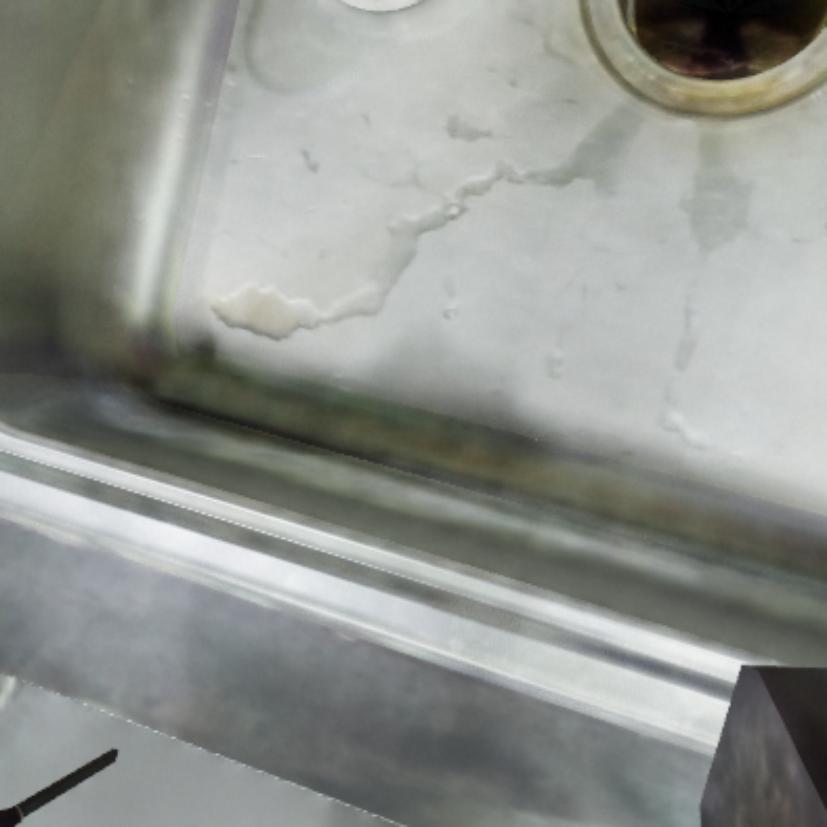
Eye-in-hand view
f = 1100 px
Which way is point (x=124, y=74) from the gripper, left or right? left
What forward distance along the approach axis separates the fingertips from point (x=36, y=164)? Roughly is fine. 36cm
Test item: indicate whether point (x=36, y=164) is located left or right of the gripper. left
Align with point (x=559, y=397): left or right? right
